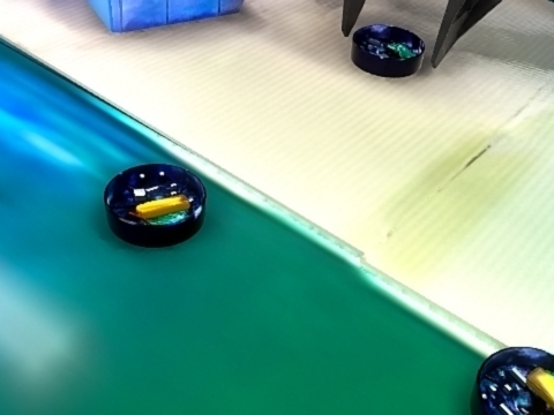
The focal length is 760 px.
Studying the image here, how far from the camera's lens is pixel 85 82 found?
53.5 cm

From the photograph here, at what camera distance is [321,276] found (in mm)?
413

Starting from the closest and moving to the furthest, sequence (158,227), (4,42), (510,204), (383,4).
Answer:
(158,227), (510,204), (4,42), (383,4)

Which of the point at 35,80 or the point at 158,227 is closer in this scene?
the point at 158,227

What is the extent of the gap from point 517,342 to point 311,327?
0.343ft

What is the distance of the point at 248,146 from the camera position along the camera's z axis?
491 millimetres

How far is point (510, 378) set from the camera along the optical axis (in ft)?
1.177

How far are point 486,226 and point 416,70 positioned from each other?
17.7 centimetres

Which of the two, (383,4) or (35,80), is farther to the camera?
(383,4)

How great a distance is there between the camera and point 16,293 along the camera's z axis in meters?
0.387

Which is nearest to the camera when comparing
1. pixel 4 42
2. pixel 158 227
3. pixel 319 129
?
pixel 158 227

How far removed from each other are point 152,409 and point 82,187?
0.165 metres

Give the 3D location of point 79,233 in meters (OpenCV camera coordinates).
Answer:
(-0.110, 0.014, 0.424)

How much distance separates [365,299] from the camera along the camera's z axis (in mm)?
402

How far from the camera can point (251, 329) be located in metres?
0.380

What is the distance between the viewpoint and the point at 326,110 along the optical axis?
53.2 centimetres

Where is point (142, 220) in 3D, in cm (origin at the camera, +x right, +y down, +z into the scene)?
(-7.5, 0.7, 42.6)

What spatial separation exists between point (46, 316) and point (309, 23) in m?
0.359

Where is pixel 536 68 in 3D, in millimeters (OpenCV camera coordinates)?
(209, -112, 605)

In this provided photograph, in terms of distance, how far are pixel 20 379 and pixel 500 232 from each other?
274mm

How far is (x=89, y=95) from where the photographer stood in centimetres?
53.3

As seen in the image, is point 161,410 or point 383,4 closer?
point 161,410

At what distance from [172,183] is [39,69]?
0.174 m
